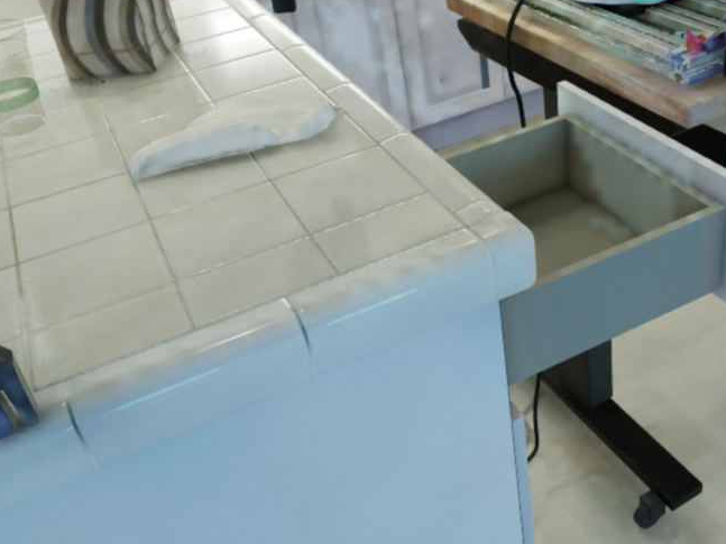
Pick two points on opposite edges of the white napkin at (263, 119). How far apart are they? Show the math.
Actual span ≈ 18.9 cm
Edges: (141, 149), (331, 103)
Span in the image = √((331 − 141)² + (149 − 103)²) = 195 px
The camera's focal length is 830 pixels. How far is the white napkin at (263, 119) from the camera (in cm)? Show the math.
Distance = focal length × actual span ÷ span in the image = 830 × 18.9 ÷ 195 = 80.4 cm
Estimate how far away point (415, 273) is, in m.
0.626
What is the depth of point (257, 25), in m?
1.147
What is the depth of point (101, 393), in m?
0.549
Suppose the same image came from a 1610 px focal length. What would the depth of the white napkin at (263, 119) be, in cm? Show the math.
Distance = focal length × actual span ÷ span in the image = 1610 × 18.9 ÷ 195 = 156.0 cm
